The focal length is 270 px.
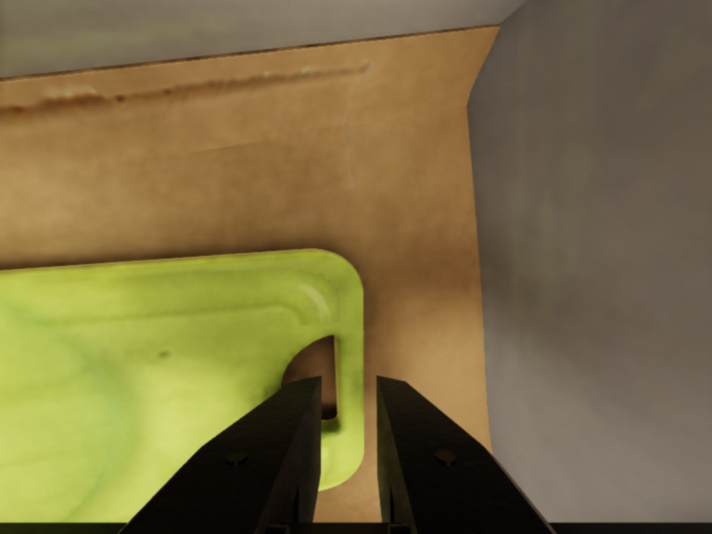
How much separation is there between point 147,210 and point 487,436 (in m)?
0.13

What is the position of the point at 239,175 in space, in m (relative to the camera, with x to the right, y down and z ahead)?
(-0.027, -0.021, 0.063)

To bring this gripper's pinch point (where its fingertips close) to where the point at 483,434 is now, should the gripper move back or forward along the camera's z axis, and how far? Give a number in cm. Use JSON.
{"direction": "forward", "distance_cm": 3.0}

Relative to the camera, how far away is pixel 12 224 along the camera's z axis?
0.06 metres

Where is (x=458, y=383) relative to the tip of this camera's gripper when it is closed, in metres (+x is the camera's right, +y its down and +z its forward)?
(0.037, -0.001, 0.023)

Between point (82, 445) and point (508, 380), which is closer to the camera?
point (82, 445)

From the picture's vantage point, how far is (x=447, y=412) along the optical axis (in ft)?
0.32

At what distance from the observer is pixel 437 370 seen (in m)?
0.09

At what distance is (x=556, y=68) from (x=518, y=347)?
6.5 centimetres

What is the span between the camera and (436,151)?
0.07 meters

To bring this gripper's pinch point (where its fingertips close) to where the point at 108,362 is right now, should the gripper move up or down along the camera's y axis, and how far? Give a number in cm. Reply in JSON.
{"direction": "up", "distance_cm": 2.1}

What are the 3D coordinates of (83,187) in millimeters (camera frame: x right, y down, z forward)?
(-56, -16, 56)

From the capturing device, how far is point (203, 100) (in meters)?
0.05

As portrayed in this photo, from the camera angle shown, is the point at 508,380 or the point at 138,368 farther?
the point at 508,380

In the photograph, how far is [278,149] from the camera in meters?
0.06

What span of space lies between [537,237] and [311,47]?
0.197ft

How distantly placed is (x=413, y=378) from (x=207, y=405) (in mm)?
61

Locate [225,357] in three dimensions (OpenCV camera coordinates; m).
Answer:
(-0.031, 0.022, 0.065)

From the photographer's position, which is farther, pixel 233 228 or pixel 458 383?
pixel 458 383

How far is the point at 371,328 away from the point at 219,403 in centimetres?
4.4

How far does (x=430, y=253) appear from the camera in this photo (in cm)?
7.9

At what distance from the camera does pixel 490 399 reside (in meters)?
0.10

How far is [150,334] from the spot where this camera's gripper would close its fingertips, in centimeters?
5.2

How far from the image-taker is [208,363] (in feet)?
0.21

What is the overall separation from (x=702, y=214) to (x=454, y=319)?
5.7cm
